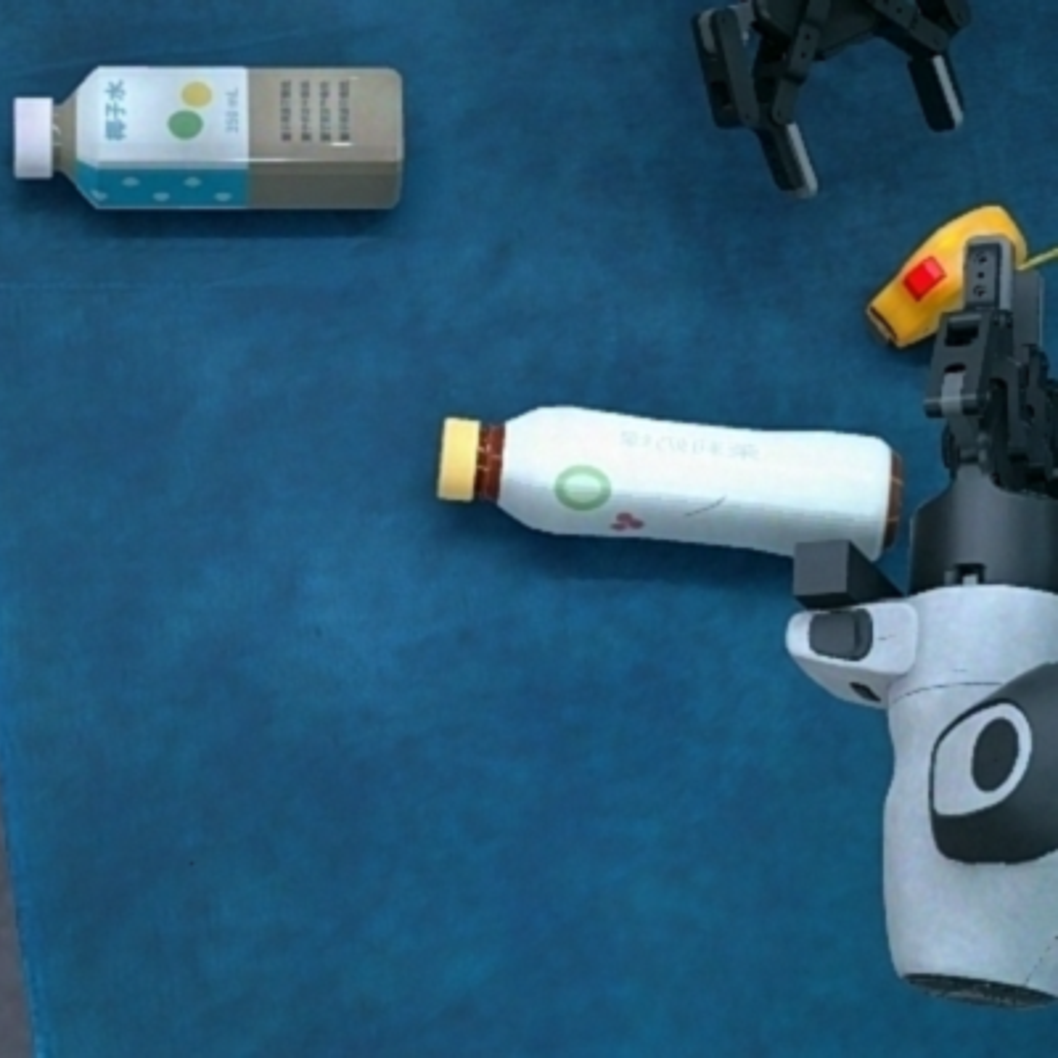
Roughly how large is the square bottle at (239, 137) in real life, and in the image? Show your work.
Real size ~ 17.6 cm
Opposite edges: (52, 137), (401, 137)
Size in pixels = 401 - 52 = 349 px
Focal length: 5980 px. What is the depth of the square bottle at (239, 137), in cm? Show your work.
Distance = focal length * real size / size in pixels = 5980 * 17.6 / 349 = 301.6 cm
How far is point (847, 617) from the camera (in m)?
2.65
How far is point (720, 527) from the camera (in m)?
2.93
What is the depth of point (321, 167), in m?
3.00
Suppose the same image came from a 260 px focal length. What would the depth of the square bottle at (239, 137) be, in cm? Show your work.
Distance = focal length * real size / size in pixels = 260 * 17.6 / 349 = 13.1 cm
